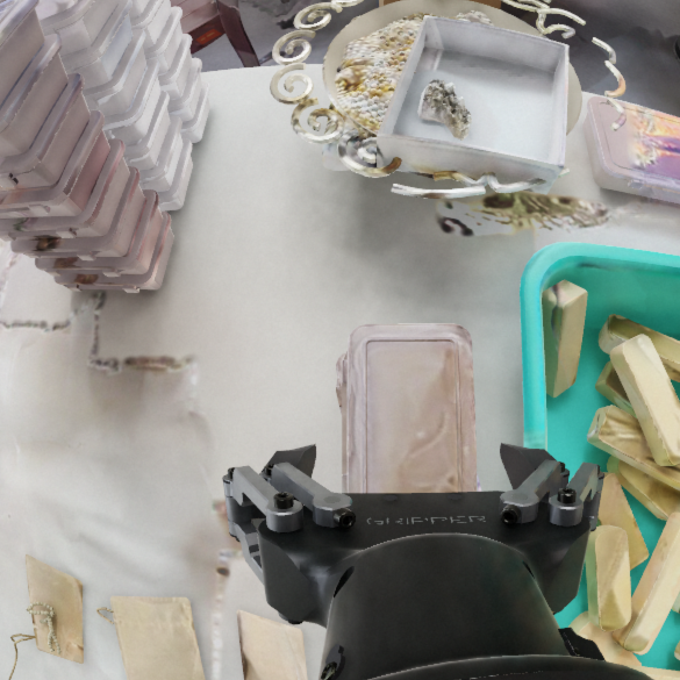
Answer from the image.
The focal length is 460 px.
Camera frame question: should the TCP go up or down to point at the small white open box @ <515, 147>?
Up.
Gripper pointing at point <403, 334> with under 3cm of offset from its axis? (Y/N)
N.
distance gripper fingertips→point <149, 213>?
25.5cm.
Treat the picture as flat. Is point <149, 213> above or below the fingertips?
Above.
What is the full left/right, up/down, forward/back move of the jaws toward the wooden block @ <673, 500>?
20.9cm right / 7.0cm down / 5.2cm forward.
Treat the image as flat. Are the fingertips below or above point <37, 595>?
Above.
